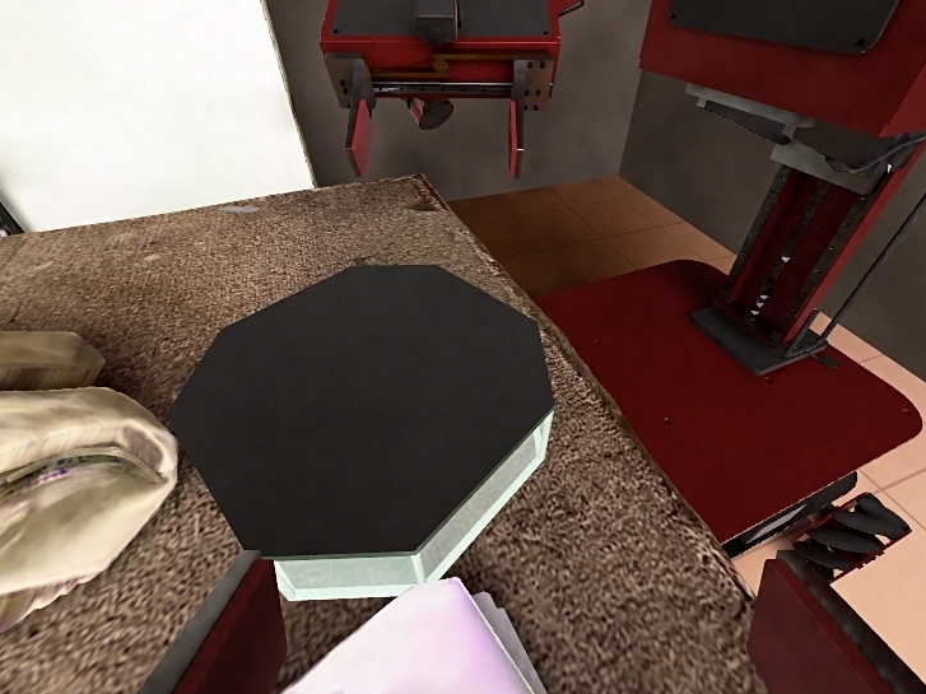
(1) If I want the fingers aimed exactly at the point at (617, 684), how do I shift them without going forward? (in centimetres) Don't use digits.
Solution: right: four centimetres, down: seven centimetres
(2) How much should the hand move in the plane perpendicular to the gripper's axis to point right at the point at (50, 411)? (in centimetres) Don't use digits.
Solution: left: sixteen centimetres, up: zero centimetres
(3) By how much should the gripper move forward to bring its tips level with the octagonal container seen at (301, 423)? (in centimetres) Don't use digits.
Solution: seven centimetres
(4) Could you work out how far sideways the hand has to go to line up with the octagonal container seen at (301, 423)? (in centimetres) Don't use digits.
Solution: left: seven centimetres
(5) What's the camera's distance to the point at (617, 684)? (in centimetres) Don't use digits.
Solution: thirteen centimetres
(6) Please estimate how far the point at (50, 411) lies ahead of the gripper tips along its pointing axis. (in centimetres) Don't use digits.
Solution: seven centimetres
